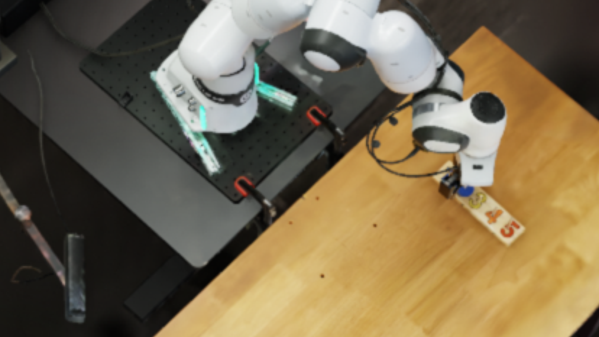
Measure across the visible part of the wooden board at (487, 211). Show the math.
Actual span ≈ 13.2 cm
Opposite edges: (470, 195), (517, 238)
Span in pixels = sqrt((517 - 470)^2 + (238 - 195)^2) = 64 px
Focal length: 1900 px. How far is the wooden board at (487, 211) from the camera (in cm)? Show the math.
Depth = focal length * actual span / span in pixels = 1900 * 13.2 / 64 = 391.9 cm
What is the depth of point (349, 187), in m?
3.956
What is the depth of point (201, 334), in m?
3.809
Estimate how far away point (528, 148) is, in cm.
401.1
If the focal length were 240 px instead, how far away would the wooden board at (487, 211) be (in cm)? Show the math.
Depth = focal length * actual span / span in pixels = 240 * 13.2 / 64 = 49.5 cm
